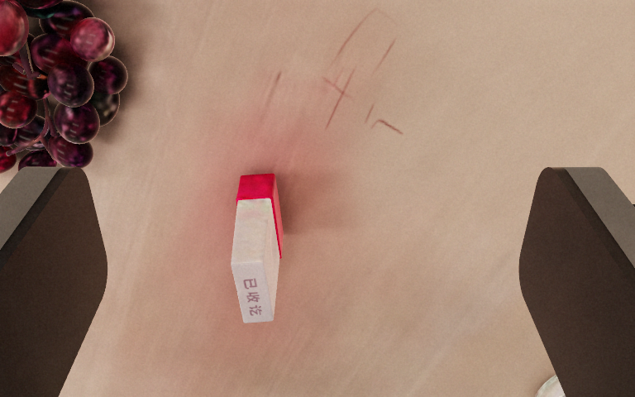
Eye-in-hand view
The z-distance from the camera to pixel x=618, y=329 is 6.2 centimetres.
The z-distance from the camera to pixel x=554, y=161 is 29.4 centimetres.
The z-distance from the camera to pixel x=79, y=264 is 8.2 centimetres.
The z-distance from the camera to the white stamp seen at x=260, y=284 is 24.9 centimetres.
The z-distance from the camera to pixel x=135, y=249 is 32.1 centimetres.
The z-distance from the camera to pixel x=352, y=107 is 27.7 centimetres.
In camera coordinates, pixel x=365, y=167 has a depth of 29.5 centimetres.
